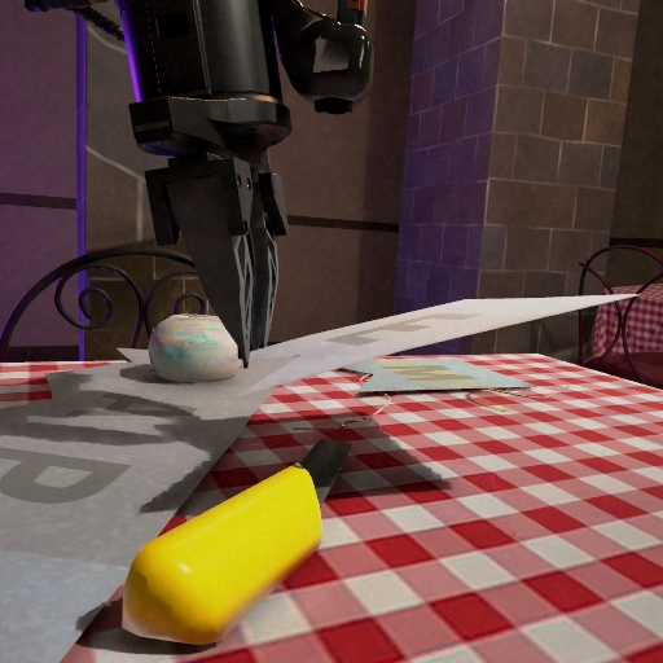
Input: I need the actual distance from point (249,16) to the black iron chair at pixel (141,250), not the on-screen one. Use centimeters.
Output: 55.4 centimetres
Input: Say the depth of point (268,325). Use centimeters.
Output: 32.5 centimetres
Input: Which of the black iron chair at pixel (141,250) and point (102,526) is at the front, depth-wise?
Output: point (102,526)
Input: What is the depth value of the pale grey pennant at pixel (437,325) in centimeters?
Output: 26.8 centimetres
Input: In this picture, how far from the camera is point (249,16) in centimeters?
Output: 26.3 centimetres
Input: Looking at this photo, what's the depth of point (48,619) in centimeters?
Output: 16.0 centimetres
